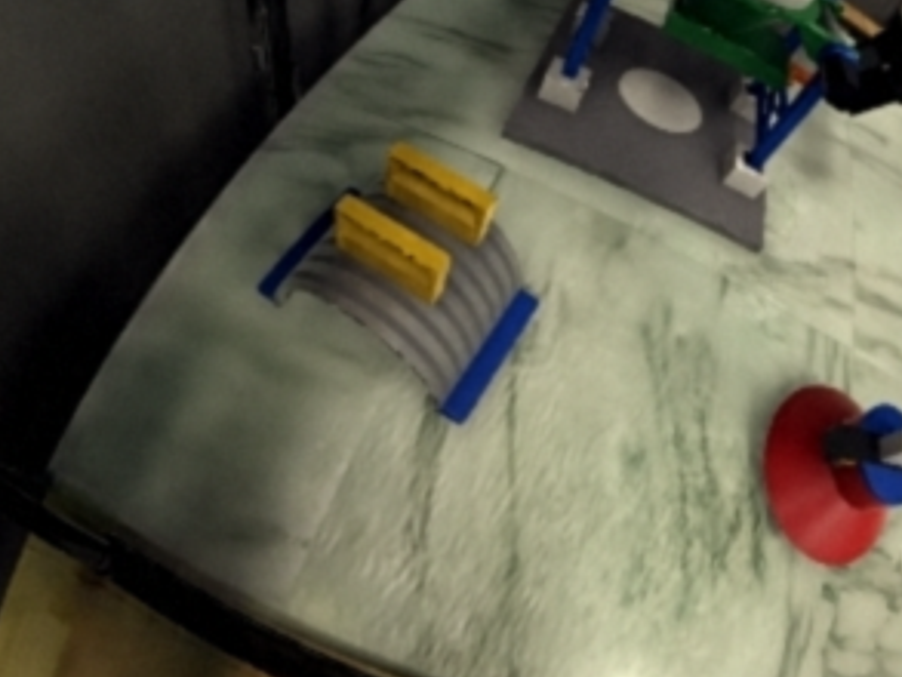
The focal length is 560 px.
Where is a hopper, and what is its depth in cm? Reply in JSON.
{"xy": [728, 7], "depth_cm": 29.4}
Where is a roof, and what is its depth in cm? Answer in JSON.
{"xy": [820, 512], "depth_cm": 29.9}
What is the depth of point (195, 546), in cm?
24.1
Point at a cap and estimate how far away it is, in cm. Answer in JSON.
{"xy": [881, 466], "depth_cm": 27.4}
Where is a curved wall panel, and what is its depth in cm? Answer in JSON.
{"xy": [389, 253], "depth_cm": 24.5}
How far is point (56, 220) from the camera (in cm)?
31.6
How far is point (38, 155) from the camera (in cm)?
27.1
